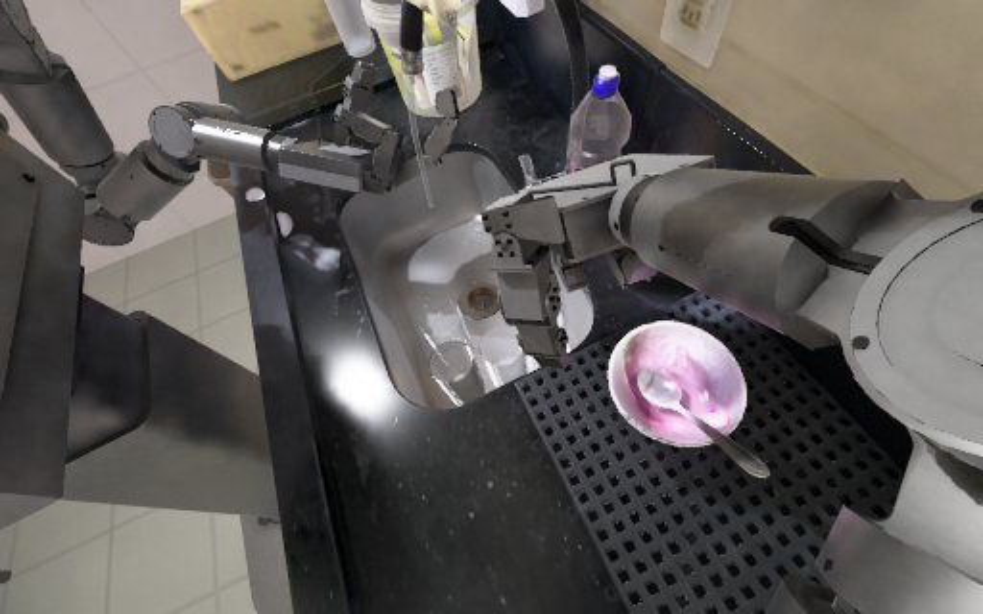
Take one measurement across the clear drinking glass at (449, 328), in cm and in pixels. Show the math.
Actual span ≈ 5.8 cm
Edge pixels: (426, 338), (464, 323)
Span in pixels = √((464 - 426)² + (338 - 323)²) = 41 px
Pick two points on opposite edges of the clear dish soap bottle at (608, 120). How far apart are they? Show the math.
Actual span ≈ 6.2 cm
Edge pixels: (570, 119), (631, 121)
Span in pixels = √((631 - 570)² + (121 - 119)²) = 61 px
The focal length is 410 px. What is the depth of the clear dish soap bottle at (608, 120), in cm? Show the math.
Distance from the camera = focal length × actual span / span in pixels = 410 × 6.2 / 61 = 41.7 cm
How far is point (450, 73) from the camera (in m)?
0.69
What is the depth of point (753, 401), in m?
0.43
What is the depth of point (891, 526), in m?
0.11
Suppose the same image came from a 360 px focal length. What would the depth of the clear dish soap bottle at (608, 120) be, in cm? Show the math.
Distance from the camera = focal length × actual span / span in pixels = 360 × 6.2 / 61 = 36.6 cm
